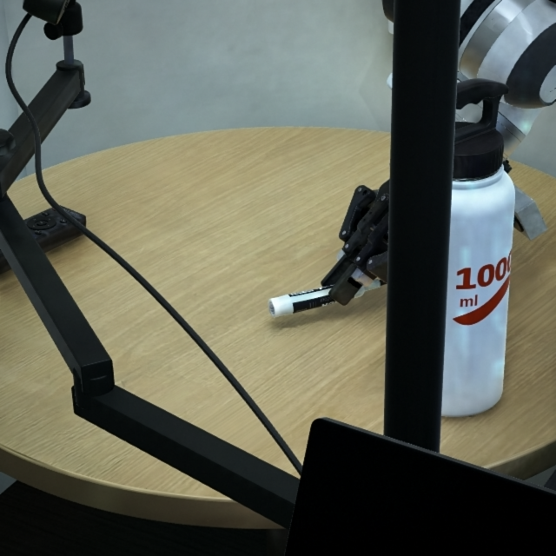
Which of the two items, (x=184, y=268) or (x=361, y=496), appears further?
(x=184, y=268)

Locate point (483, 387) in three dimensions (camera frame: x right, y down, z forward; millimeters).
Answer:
(173, 93, 1193)

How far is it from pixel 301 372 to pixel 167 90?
2.521 ft

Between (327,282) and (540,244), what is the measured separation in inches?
10.55

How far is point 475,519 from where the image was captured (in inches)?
21.27

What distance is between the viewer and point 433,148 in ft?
2.014

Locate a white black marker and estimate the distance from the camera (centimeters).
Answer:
(314, 297), 133.0 centimeters

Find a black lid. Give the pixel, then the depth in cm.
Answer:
(479,162), 110.2 cm

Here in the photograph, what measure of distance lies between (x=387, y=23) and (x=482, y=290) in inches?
26.23

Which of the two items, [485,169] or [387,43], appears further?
[387,43]

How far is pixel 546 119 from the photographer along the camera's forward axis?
5.511 ft

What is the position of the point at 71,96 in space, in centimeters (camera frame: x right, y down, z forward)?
(-17.8, -15.6, 122.3)

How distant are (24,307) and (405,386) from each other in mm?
778

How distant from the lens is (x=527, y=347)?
1301 millimetres

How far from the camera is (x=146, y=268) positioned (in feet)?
4.771

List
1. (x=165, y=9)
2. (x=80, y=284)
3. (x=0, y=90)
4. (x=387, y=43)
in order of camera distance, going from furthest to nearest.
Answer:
(x=0, y=90) → (x=165, y=9) → (x=387, y=43) → (x=80, y=284)

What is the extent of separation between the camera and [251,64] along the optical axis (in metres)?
1.851

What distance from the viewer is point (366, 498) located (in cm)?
56.3

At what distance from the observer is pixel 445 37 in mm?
592
